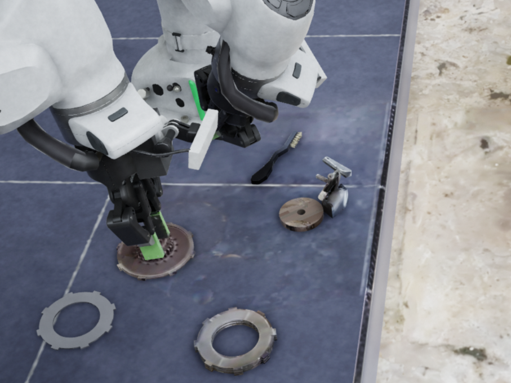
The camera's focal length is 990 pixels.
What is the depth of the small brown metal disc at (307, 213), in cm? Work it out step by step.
True span ≈ 6.3 cm
Edges: (279, 217), (323, 211)
Span in the image = √((323 − 279)² + (217 − 211)²) = 44 px
Depth = focal length × true span ÷ span in the image = 990 × 6.3 ÷ 44 = 141.8 cm
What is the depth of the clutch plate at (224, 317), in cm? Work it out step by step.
True span ≈ 9.9 cm
Edges: (200, 355), (269, 322)
Span in the image = √((269 − 200)² + (355 − 322)²) = 76 px
Depth = focal length × true span ÷ span in the image = 990 × 9.9 ÷ 76 = 129.0 cm
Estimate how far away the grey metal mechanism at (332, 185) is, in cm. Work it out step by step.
True span ≈ 7.9 cm
Edges: (329, 215), (335, 161)
Span in the image = √((335 − 329)² + (215 − 161)²) = 54 px
Depth = focal length × true span ÷ span in the image = 990 × 7.9 ÷ 54 = 144.8 cm
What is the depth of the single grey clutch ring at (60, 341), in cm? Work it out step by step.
True span ≈ 10.0 cm
Edges: (45, 341), (107, 299)
Span in the image = √((107 − 45)² + (341 − 299)²) = 75 px
Depth = focal length × true span ÷ span in the image = 990 × 10.0 ÷ 75 = 132.0 cm
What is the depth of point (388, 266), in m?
1.570
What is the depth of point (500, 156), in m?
1.761
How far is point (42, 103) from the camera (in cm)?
96.0
